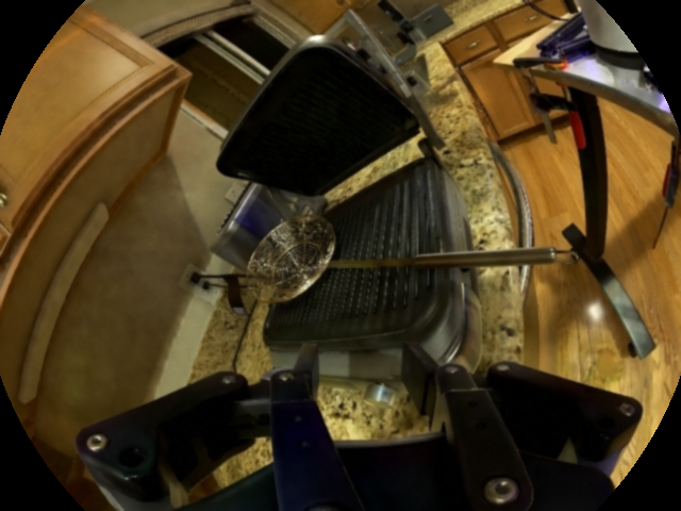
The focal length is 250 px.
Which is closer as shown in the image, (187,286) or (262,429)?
(262,429)

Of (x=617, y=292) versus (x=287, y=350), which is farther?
(x=617, y=292)

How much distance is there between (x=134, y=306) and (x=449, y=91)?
0.968 metres

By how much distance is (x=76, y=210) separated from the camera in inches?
10.58

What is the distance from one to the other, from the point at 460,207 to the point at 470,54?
55.65 inches

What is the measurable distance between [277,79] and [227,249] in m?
0.389

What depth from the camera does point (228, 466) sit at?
1.152 ft

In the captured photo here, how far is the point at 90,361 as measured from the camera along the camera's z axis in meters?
0.330

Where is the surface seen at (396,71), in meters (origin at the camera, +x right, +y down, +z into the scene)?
(0.068, -0.223, 0.240)

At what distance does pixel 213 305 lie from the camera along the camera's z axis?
0.596 m

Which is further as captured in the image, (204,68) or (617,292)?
(204,68)

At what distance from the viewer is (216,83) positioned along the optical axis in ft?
2.636

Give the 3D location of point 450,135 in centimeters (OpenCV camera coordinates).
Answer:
(21.4, -23.3, 41.3)

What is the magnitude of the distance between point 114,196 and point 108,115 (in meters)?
0.284

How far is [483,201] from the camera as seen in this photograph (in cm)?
28.5

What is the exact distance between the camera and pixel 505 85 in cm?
101.5

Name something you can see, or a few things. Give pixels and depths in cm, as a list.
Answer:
- drawer [463,50]: 93.8 cm
- metal wire skimmer spoon [419,261]: 19.0 cm
- cabinet door [495,82]: 103.0 cm

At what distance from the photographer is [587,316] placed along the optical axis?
629 mm
